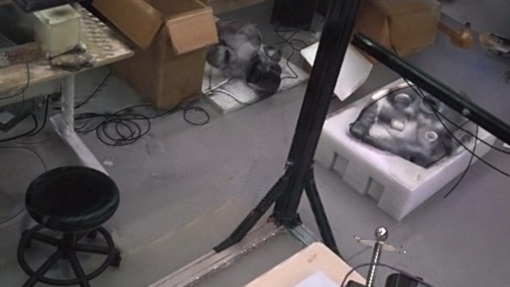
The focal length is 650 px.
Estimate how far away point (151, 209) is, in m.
2.859
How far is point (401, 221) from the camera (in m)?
3.139
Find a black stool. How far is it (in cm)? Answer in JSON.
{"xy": [63, 199], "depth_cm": 218.6}
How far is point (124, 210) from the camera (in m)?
2.818
